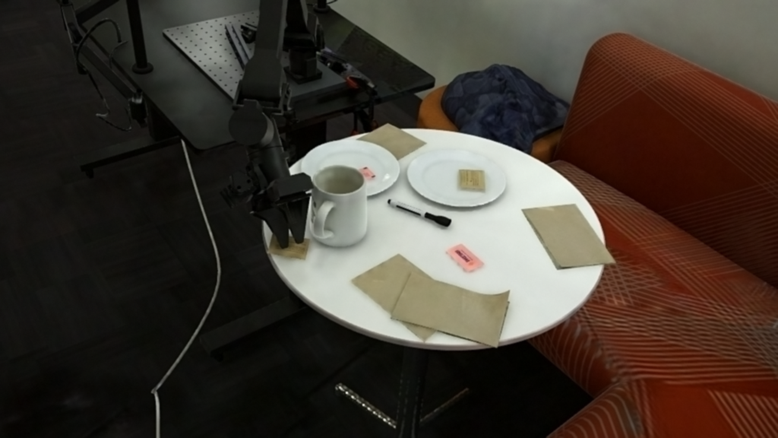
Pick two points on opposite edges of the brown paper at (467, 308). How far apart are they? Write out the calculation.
Real size ≈ 16.3 cm
Edge pixels: (402, 291), (505, 319)
Apparent size = √((505 − 402)² + (319 − 291)²) = 107 px
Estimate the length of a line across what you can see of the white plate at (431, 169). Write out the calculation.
Real size ≈ 18.6 cm
Edge pixels: (407, 171), (505, 184)
Apparent size = √((505 − 407)² + (184 − 171)²) = 99 px
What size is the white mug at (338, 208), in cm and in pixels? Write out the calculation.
Real size ≈ 13.6 cm
Edge pixels: (338, 165), (338, 246)
Apparent size = 246 − 165 = 81 px
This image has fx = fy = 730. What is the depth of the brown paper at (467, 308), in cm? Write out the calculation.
Distance = focal length × real size / apparent size = 730 × 16.3 / 107 = 111.2 cm
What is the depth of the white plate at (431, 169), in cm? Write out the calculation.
Distance = focal length × real size / apparent size = 730 × 18.6 / 99 = 137.2 cm
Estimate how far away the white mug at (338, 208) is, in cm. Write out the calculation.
Distance = focal length × real size / apparent size = 730 × 13.6 / 81 = 122.6 cm
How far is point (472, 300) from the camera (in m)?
1.14
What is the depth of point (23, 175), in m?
2.50
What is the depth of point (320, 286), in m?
1.15
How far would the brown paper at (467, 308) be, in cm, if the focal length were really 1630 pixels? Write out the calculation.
Distance = focal length × real size / apparent size = 1630 × 16.3 / 107 = 248.3 cm
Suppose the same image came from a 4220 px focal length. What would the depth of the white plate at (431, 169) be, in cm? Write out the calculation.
Distance = focal length × real size / apparent size = 4220 × 18.6 / 99 = 792.8 cm
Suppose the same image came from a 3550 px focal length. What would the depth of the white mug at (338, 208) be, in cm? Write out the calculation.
Distance = focal length × real size / apparent size = 3550 × 13.6 / 81 = 596.0 cm
